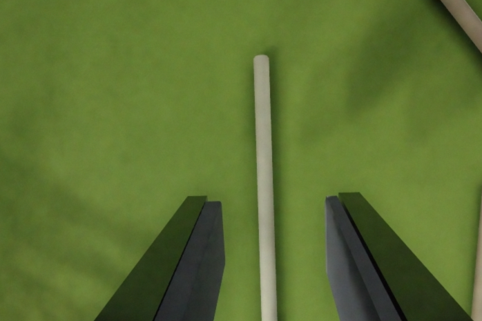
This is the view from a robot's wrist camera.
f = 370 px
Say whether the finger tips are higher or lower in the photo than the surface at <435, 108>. lower
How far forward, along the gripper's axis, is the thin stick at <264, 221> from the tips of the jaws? approx. 2.3 cm
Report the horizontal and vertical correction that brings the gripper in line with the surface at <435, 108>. right: 4.4 cm; up: 2.1 cm
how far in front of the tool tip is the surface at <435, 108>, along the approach approx. 3.4 cm
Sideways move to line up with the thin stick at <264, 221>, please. left: 0.2 cm
